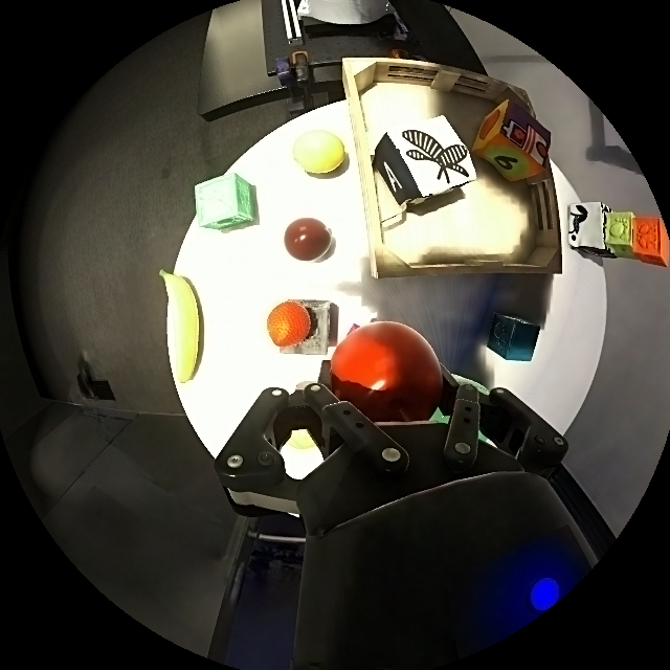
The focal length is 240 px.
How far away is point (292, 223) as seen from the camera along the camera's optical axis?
24.0cm

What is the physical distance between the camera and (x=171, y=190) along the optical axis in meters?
1.15

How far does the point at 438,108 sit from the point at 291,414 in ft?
1.33

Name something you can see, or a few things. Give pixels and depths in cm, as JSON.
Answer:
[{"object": "teal block", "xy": [514, 341], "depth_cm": 25.9}, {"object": "dark red plum", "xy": [312, 239], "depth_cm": 23.5}, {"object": "patterned block", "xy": [582, 227], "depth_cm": 21.1}, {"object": "yellow banana", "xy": [187, 327], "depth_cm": 28.5}, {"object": "small orange fruit", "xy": [282, 320], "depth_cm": 21.3}, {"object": "green block", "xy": [227, 192], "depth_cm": 21.6}]

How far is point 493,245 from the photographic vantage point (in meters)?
0.27

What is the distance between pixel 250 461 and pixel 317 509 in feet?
0.09

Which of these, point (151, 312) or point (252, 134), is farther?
point (151, 312)

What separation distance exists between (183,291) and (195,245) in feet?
0.22

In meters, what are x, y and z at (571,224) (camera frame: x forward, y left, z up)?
(0.235, -0.404, 0.189)

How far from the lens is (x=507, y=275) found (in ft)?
0.93

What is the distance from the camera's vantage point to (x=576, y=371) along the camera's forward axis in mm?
327

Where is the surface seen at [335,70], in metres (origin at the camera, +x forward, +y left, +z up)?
(0.240, -0.001, 0.475)

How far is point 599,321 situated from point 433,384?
55.4 cm

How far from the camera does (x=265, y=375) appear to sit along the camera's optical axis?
34.0 cm

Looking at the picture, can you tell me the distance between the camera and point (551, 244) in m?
0.23

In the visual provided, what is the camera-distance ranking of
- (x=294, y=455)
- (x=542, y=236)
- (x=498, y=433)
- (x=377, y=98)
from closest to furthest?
(x=498, y=433)
(x=377, y=98)
(x=542, y=236)
(x=294, y=455)

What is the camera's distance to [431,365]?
124mm

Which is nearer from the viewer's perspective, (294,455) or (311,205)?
(311,205)
